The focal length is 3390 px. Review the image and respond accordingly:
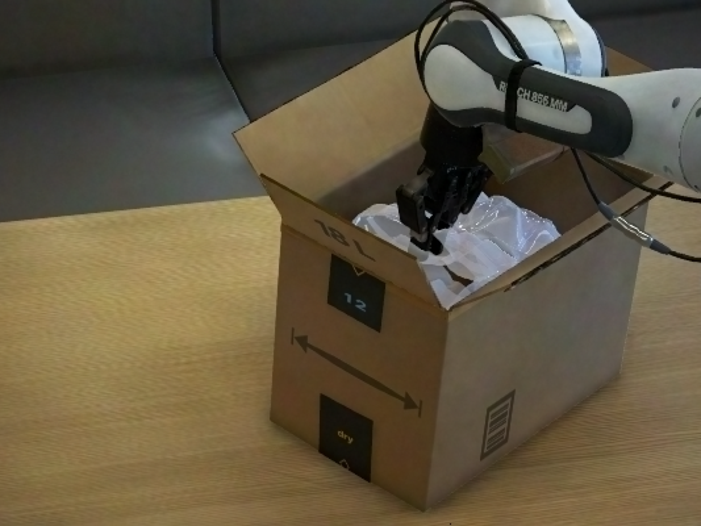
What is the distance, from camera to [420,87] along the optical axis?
354.1 centimetres

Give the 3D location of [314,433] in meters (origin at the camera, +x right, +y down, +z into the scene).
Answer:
(-0.037, 0.176, 3.504)

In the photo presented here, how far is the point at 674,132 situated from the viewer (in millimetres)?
3006

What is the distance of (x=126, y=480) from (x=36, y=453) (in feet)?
0.33

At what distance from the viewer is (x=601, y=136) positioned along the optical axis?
9.962ft

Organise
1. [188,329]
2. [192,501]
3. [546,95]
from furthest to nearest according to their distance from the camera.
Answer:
[188,329]
[192,501]
[546,95]

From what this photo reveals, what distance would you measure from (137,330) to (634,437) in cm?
54.5

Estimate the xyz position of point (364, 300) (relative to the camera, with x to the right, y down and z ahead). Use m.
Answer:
(0.014, 0.037, 3.360)

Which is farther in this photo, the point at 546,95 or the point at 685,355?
the point at 685,355

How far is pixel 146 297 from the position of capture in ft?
12.13

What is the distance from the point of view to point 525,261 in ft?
10.98

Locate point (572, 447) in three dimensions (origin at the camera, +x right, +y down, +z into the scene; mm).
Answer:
(233, 194, 3552)

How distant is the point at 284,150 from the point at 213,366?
0.31 meters

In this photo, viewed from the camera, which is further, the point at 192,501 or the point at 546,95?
the point at 192,501

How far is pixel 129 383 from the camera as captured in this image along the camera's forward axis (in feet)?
11.74

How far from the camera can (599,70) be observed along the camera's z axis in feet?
10.53

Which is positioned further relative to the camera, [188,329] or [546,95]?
[188,329]

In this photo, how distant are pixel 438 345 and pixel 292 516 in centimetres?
25.3

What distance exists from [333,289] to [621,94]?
0.47 meters

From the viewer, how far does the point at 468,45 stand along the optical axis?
123.44 inches

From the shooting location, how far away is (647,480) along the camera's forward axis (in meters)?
3.52

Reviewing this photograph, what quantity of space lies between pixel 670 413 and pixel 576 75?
552mm

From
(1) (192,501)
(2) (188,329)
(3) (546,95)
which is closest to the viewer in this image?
(3) (546,95)
